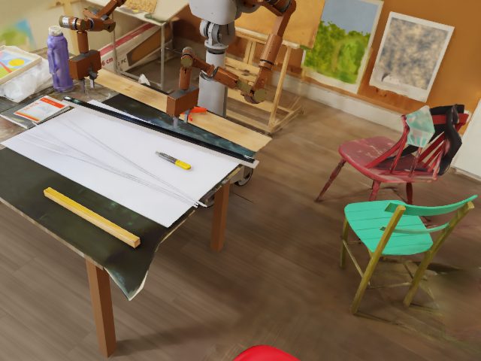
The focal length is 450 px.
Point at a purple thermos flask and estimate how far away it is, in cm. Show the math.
Location: (60, 80)
Endpoints: (55, 36), (64, 92)
Size in pixels = sqrt((64 - 55)^2 + (92 - 36)^2) = 57 px
Real size ≈ 27.0 cm
Distance = focal length * real size / size in pixels = 450 * 27.0 / 57 = 213.2 cm
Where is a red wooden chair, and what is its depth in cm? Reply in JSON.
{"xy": [370, 165], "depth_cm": 245.4}
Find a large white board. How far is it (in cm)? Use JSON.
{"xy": [114, 134], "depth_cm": 194.1}
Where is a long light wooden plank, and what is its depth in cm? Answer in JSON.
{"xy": [236, 135], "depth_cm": 203.0}
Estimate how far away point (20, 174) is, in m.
1.660
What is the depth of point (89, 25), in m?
1.975
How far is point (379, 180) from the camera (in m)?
2.415
